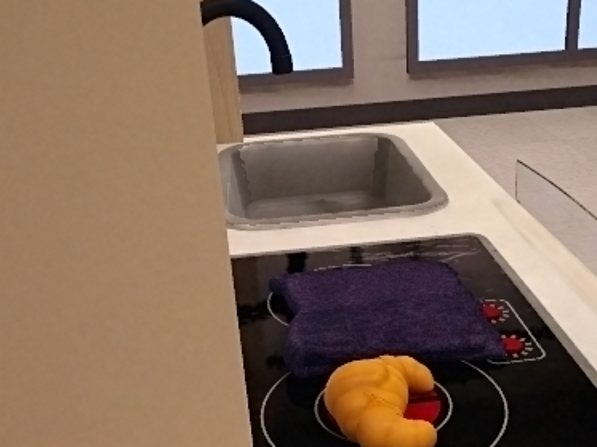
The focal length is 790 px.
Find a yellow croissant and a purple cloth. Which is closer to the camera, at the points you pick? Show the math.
Yellow croissant: pixel (378, 412), depth ~ 30.9 cm
Purple cloth: pixel (445, 311), depth ~ 38.6 cm
Depths: 30.9 < 38.6
Answer: yellow croissant
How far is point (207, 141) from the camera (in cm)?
18.9
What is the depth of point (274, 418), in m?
0.34
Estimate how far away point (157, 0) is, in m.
0.17
